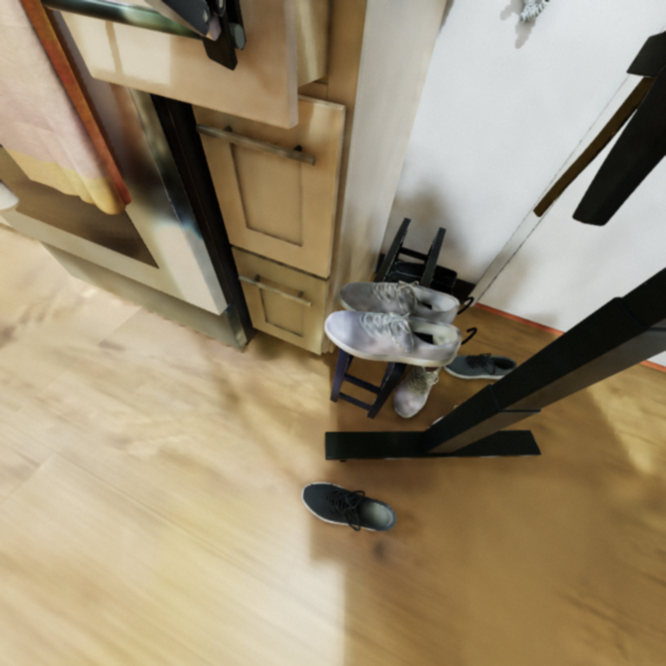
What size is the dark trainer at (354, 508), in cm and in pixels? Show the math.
Actual span: about 23.6 cm
Edges: (301, 492), (396, 522)
Span in pixels = sqrt((396 - 301)^2 + (522 - 492)^2) = 100 px
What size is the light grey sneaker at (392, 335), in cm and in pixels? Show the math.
Actual span: about 29.4 cm
Edges: (324, 328), (462, 344)
Span in pixels = sqrt((462 - 324)^2 + (344 - 328)^2) = 139 px
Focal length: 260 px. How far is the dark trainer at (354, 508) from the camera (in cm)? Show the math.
Depth = focal length * actual span / span in pixels = 260 * 23.6 / 100 = 61.4 cm
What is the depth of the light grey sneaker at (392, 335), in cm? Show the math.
Depth = focal length * actual span / span in pixels = 260 * 29.4 / 139 = 55.0 cm
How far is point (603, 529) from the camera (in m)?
0.702
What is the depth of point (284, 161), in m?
0.408
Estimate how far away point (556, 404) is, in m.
0.908
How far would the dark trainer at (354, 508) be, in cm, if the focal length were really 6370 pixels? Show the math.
Depth = focal length * actual span / span in pixels = 6370 * 23.6 / 100 = 1503.3 cm
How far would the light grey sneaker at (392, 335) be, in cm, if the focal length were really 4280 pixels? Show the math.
Depth = focal length * actual span / span in pixels = 4280 * 29.4 / 139 = 905.3 cm
